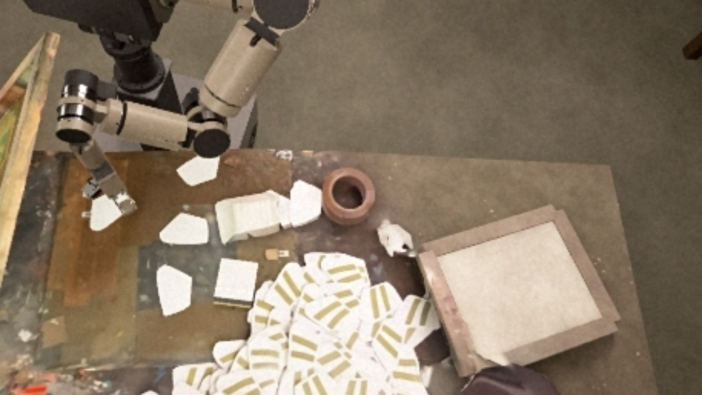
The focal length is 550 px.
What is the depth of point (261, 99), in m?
2.32
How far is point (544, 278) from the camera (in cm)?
116.5
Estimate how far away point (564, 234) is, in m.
1.21
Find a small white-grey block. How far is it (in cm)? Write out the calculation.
Location: (235, 271)
Opposite edges: (232, 305), (239, 259)
Apparent span = √((239 - 232)² + (305 - 259)²) = 47 px
Real span ≈ 9.5 cm
Distance from the camera = focal length × real span / apparent span = 550 × 9.5 / 47 = 111.2 cm
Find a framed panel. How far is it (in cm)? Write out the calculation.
Location: (496, 318)
Opposite edges: (492, 222), (543, 359)
Apparent span = √((543 - 492)² + (359 - 222)²) = 146 px
Real span ≈ 28.9 cm
Distance from the camera = focal length × real span / apparent span = 550 × 28.9 / 146 = 108.9 cm
